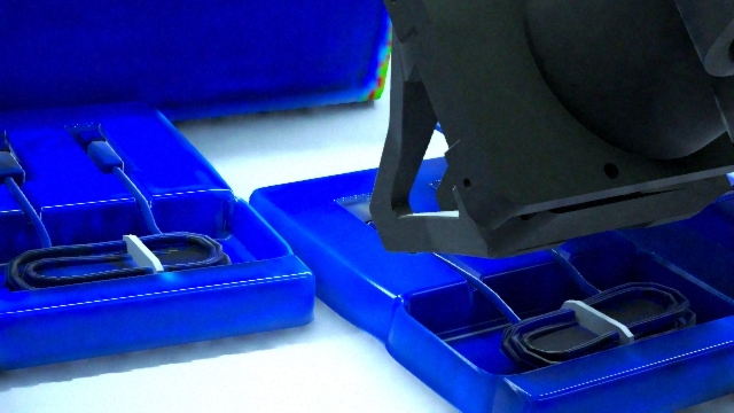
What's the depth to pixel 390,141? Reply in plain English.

Looks like 41.5 cm.

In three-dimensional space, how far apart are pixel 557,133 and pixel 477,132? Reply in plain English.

That's roughly 2.1 cm.

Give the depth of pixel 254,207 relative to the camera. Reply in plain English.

51.5 cm.

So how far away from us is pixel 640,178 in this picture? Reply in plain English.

34.8 cm from the camera.

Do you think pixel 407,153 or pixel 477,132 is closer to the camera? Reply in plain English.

Pretty sure it's pixel 477,132.

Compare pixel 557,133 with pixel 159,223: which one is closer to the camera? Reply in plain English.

Pixel 557,133.

